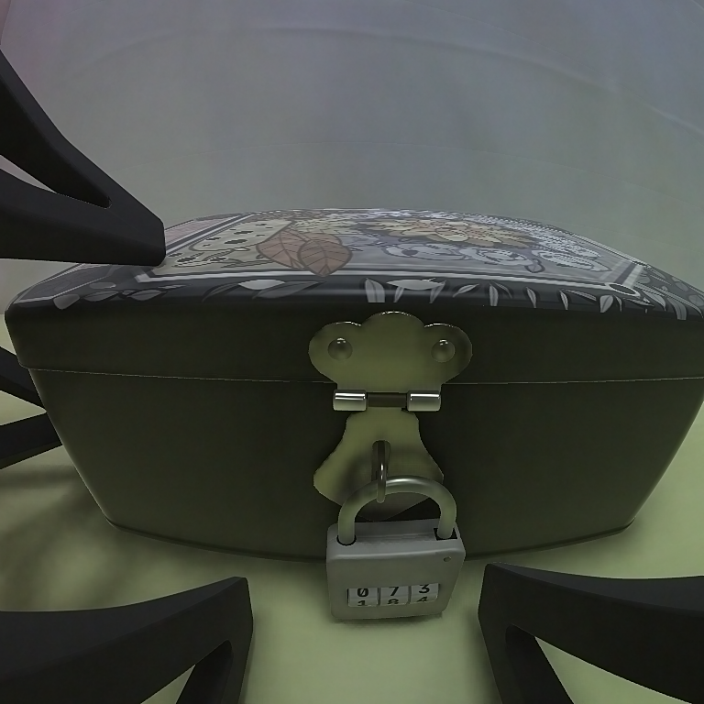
What's the depth to point (155, 226)? Measure in mm. -> 65 millimetres.
what depth is the silver combination padlock at (375, 574) at
Measure in mm. -> 57 millimetres.
Is point (447, 206) nearer to the point the photo was taken from than point (382, 595)? -> No.
Which is closer: point (640, 306), point (310, 118)? -> Point (640, 306).
Need depth of point (415, 227) from the camera. Measure in mm. -> 99 millimetres.
How far into the scene is point (19, 225), counting from the camera? Measure in mm. -> 34 millimetres.
